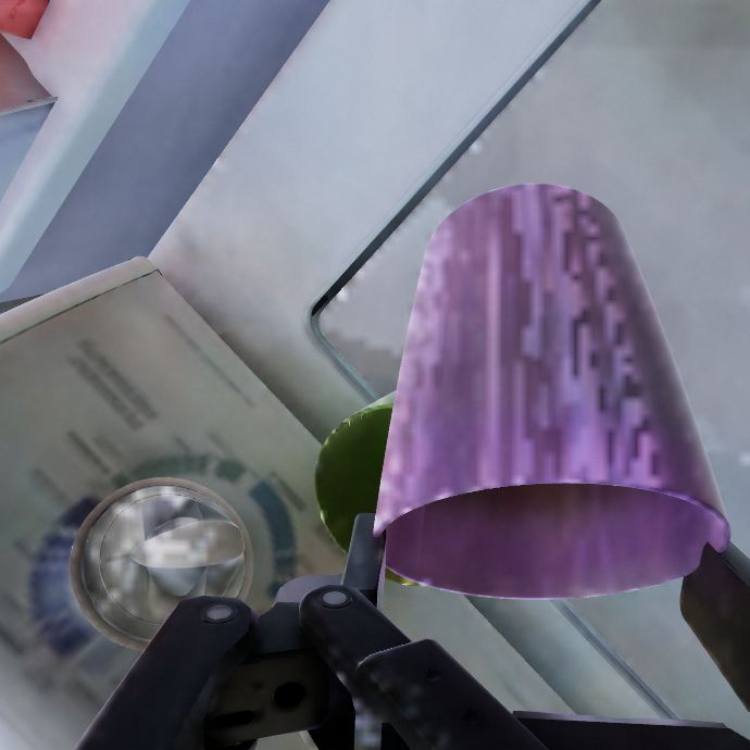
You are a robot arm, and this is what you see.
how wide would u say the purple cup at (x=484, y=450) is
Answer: Edge to edge, the purple cup at (x=484, y=450) spans 6.4 centimeters.
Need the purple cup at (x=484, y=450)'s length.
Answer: The estimated length of the purple cup at (x=484, y=450) is 10.4 centimeters.
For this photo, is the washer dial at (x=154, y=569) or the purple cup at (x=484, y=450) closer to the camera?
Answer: Comparing the washer dial at (x=154, y=569) with the purple cup at (x=484, y=450), the nearer to the camera is the purple cup.
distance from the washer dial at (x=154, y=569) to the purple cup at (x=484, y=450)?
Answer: distance from the washer dial at (x=154, y=569) to the purple cup at (x=484, y=450) is roughly 17.8 centimeters
